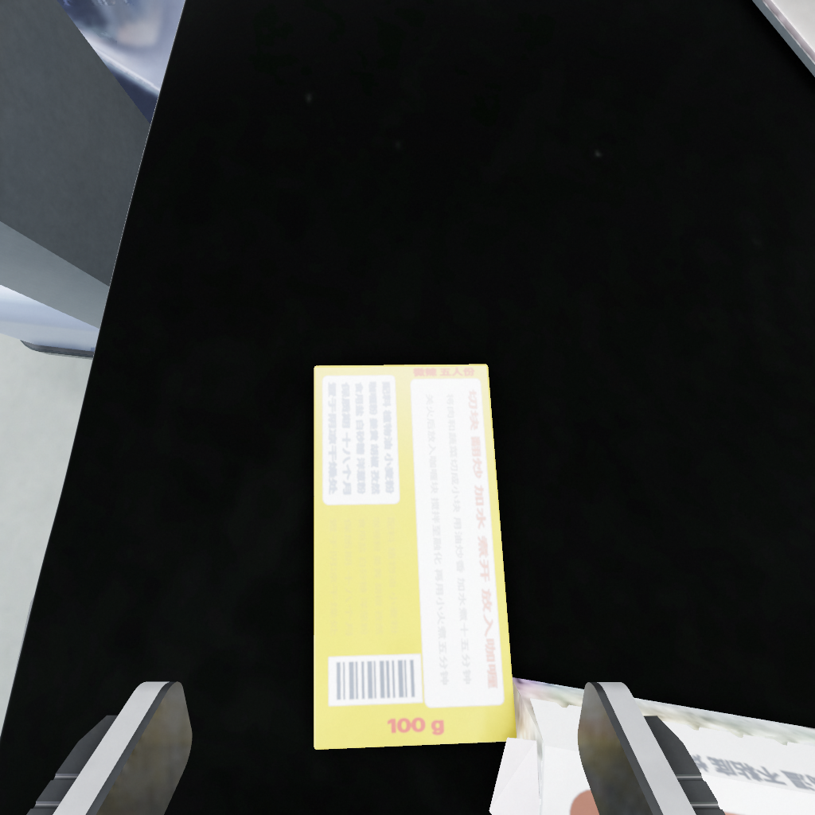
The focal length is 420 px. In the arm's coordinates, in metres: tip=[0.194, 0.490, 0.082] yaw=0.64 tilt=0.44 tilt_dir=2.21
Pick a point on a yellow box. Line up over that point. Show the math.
Yellow box: pixel (431, 645)
Going straight down, the gripper lands at: (394, 594)
Error right in the picture ≈ 0.014 m
Error up in the picture ≈ -0.018 m
Picture right, in the arm's axes = (cos(yaw), sin(yaw)) = (cos(0.64), sin(0.64)) = (0.802, 0.597)
Picture up, in the arm's axes = (-sin(yaw), cos(yaw)) = (-0.597, 0.802)
Move = error right × picture right + error up × picture up = 0.014 × (0.802, 0.597) + (-0.018) × (-0.597, 0.802) = (0.022, -0.006) m
New position = tip + move = (0.194, 0.490) + (0.022, -0.006) = (0.216, 0.484) m
Distance to move = √(0.022² + (-0.006)²) = 0.023 m
Lined up before moving (within 0.02 m)? 0.023 ≥ 0.02, so no
